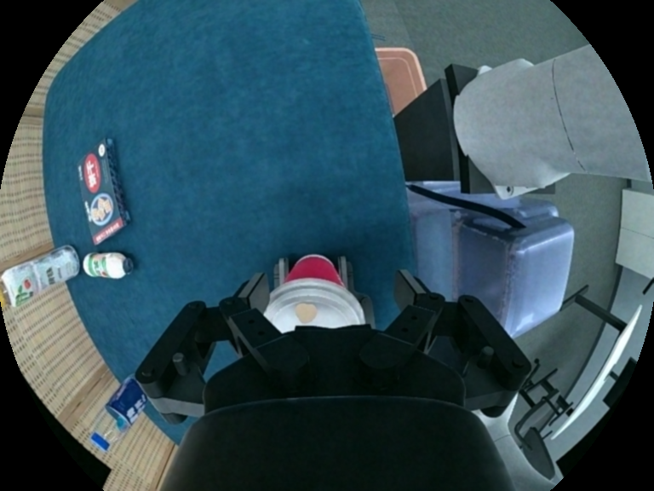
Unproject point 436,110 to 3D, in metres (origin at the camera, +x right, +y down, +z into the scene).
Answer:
(0.149, -0.183, 0.248)

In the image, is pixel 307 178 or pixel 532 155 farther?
pixel 307 178

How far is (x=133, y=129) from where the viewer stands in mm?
212

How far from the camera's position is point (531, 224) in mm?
277

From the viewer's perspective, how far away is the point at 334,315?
0.155 m

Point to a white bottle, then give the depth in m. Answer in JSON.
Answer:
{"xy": [68, 255], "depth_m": 0.226}

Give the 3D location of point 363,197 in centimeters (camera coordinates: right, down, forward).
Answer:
(4.1, -5.4, 25.1)

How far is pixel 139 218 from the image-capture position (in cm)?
24.6

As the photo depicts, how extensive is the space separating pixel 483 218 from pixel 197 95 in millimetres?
504

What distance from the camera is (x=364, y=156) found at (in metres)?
0.239

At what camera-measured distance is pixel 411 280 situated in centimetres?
12.5

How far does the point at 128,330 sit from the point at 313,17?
585 millimetres

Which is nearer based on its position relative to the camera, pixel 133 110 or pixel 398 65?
pixel 133 110

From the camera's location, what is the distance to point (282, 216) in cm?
25.4

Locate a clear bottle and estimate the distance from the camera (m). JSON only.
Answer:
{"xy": [129, 406], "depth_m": 0.247}

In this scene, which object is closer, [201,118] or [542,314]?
[201,118]

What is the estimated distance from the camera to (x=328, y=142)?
23.4 centimetres

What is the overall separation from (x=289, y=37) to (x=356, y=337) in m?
0.316

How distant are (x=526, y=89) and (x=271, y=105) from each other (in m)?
0.260
